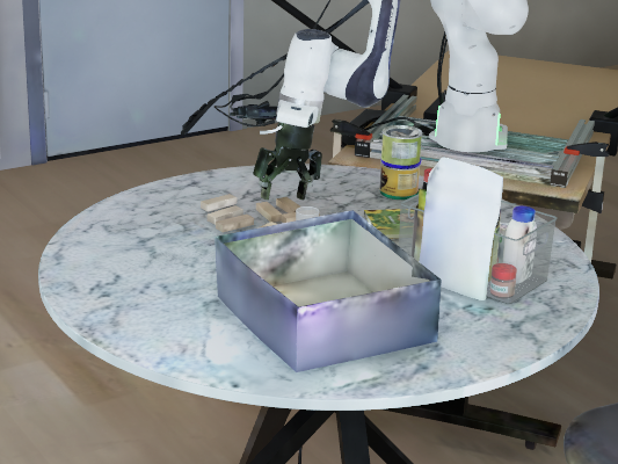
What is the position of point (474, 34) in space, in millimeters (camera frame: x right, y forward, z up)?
(381, 2866, 454)

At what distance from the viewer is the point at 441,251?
7.372 feet

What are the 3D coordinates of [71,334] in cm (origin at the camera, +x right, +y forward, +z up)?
(-39.3, 207.6, -17.0)

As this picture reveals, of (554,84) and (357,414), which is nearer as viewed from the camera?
(357,414)

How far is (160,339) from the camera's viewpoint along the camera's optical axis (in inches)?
80.70

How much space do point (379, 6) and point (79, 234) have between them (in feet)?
2.433

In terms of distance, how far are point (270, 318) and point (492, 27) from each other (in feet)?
3.498

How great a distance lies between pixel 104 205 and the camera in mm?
2572

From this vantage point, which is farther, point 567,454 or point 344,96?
point 344,96

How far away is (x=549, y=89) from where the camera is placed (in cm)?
355.5

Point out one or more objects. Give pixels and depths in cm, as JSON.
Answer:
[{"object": "wooden block", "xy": [225, 201], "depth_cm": 258.1}, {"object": "white paper", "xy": [464, 223], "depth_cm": 220.1}, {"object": "clear organizer", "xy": [506, 284], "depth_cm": 219.7}, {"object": "can", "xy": [406, 187], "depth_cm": 264.7}, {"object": "shoe box", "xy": [328, 309], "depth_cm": 193.7}]

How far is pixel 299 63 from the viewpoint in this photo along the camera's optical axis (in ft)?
8.006

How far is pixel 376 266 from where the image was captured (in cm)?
220.7

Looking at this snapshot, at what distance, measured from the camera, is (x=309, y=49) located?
2.433m

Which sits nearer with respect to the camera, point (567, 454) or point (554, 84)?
point (567, 454)

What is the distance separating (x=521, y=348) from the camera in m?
2.059

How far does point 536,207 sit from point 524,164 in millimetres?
110

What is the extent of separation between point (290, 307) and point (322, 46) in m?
0.699
